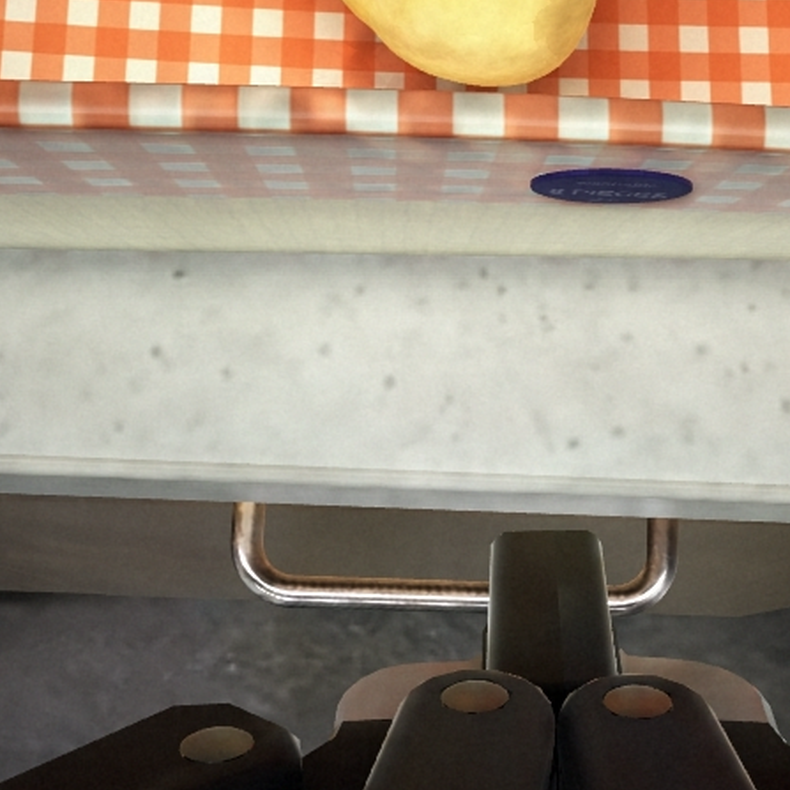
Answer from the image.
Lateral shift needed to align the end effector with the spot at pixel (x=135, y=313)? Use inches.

I need to move sideways to line up with the spot at pixel (x=135, y=313), and the move is 3 inches to the left.

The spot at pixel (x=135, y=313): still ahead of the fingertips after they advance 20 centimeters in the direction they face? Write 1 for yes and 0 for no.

0

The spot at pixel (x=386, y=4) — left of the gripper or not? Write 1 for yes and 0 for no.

1

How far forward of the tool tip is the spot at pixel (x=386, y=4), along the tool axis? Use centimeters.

The approach depth from the fingertips to the spot at pixel (x=386, y=4) is about 6 centimeters.

